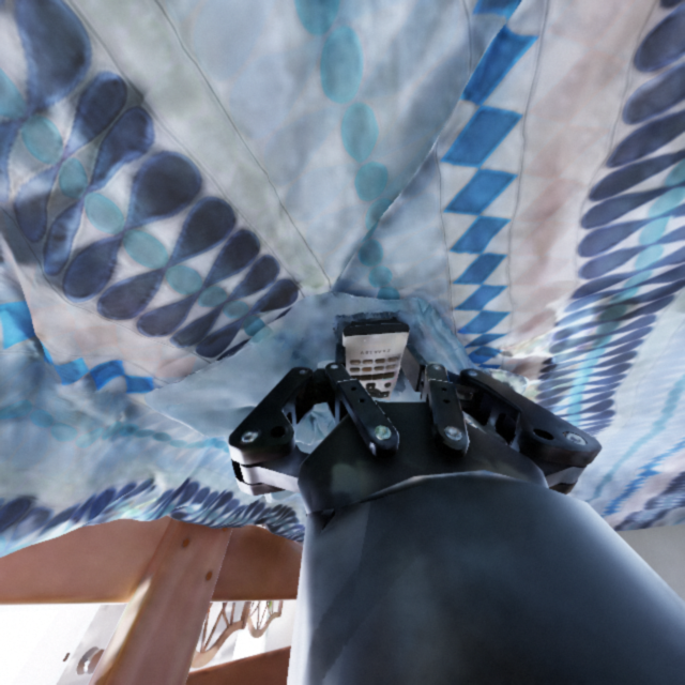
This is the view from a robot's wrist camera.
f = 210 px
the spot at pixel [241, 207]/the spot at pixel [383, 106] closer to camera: The spot at pixel [383, 106]
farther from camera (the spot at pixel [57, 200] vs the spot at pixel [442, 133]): The spot at pixel [442, 133]
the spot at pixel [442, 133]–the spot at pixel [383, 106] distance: 41mm
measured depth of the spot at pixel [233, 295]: 136mm
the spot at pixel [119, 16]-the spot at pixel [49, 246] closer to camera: The spot at pixel [119, 16]
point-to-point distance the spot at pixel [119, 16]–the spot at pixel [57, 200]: 64mm
